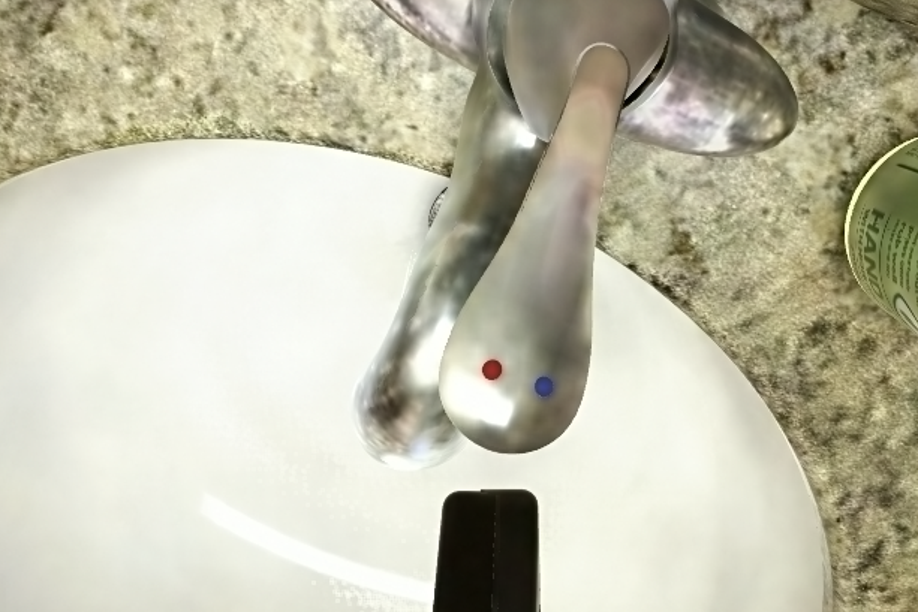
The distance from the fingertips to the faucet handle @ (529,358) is 0.041 meters.
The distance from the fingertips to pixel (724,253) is 0.205 meters.
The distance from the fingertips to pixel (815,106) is 0.219 meters.
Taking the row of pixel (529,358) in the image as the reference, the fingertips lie below it.
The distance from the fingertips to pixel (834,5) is 0.229 meters.
